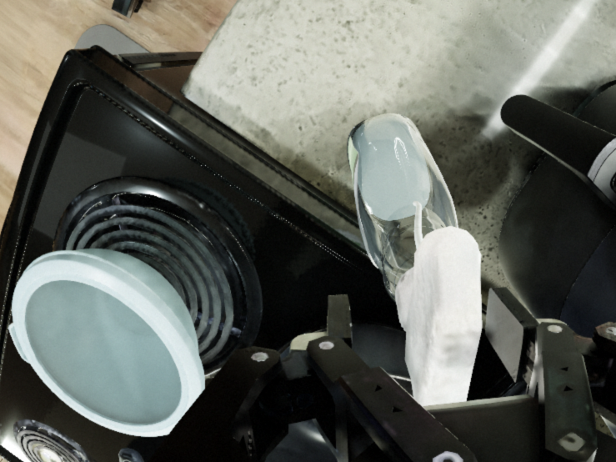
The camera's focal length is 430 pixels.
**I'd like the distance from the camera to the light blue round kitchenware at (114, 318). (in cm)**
29.6

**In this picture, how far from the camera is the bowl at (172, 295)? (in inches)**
12.8

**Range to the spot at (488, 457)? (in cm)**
7.2

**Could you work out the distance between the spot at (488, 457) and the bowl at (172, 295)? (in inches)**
11.5

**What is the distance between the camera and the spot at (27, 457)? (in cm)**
57.5

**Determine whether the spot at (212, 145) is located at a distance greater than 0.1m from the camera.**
Yep

